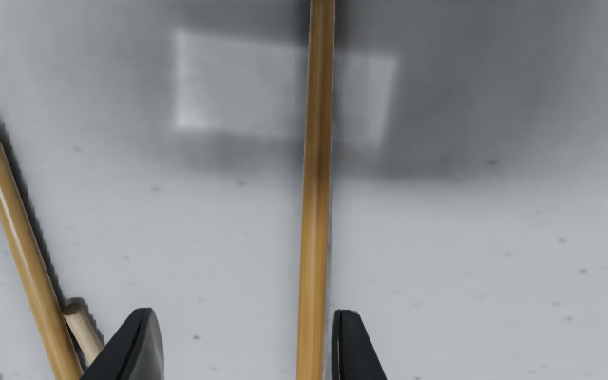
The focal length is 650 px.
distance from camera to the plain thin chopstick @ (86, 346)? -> 165 mm
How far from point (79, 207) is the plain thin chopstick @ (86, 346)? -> 41 mm
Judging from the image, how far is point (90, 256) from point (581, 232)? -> 111 mm
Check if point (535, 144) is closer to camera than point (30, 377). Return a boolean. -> true
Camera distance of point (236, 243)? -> 148 mm
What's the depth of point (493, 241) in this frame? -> 143 mm
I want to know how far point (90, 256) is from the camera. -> 154 mm
